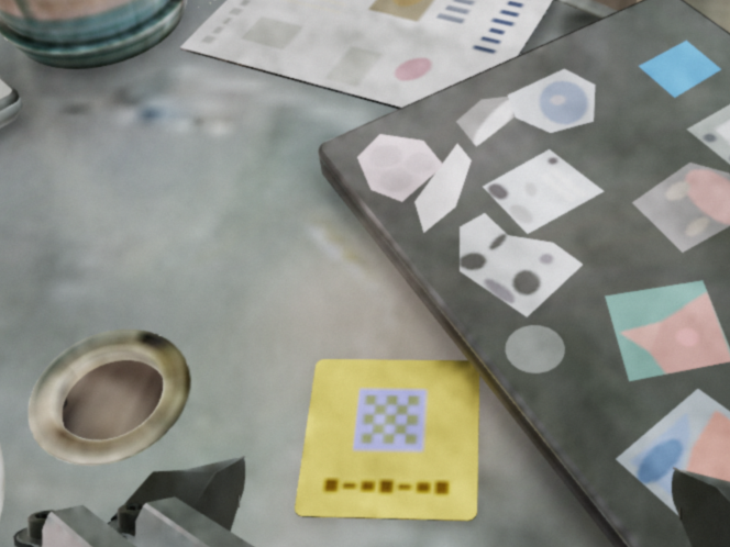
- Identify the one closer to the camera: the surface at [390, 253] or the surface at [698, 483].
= surface at [698, 483]
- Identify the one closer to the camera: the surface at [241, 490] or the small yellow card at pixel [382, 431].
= surface at [241, 490]
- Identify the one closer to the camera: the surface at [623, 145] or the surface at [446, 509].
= surface at [446, 509]
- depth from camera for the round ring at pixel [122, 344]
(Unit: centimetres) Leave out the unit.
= 48.7
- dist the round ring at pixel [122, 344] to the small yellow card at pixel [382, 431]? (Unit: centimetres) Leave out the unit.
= 14.0
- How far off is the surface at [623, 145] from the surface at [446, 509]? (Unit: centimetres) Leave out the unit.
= 21.5
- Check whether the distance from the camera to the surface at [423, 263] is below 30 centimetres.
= no
